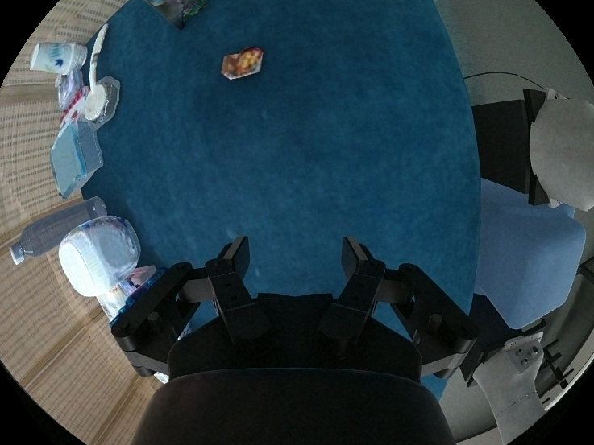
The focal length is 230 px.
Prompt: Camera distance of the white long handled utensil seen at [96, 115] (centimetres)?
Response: 22.7 cm

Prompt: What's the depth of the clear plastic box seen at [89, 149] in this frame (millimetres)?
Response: 255 mm

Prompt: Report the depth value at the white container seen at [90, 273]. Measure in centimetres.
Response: 22.3 cm

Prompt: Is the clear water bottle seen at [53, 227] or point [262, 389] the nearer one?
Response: point [262, 389]

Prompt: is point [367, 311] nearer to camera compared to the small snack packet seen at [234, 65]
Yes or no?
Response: yes

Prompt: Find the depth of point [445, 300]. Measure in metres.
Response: 0.077 m

